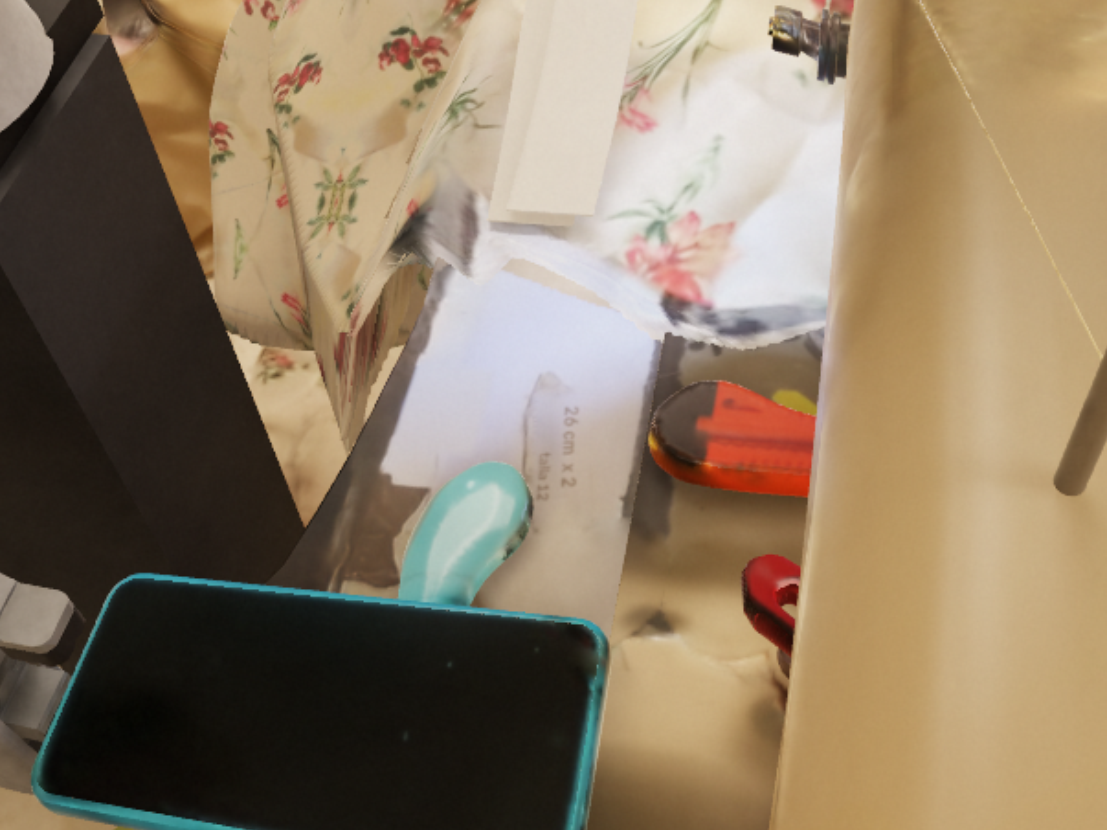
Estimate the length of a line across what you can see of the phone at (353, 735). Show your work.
Actual size ≈ 17.0 cm
Endpoints: (60, 705), (596, 761)
Apparent size = sqrt((596 - 60)^2 + (761 - 705)^2) = 539 px
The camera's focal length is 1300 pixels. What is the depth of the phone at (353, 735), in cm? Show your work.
Depth = focal length * actual size / apparent size = 1300 * 17.0 / 539 = 41.0 cm
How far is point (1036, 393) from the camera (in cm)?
19.9
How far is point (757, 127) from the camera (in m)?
0.58
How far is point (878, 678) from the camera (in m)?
0.18
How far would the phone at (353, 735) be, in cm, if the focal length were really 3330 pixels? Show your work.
Depth = focal length * actual size / apparent size = 3330 * 17.0 / 539 = 105.0 cm
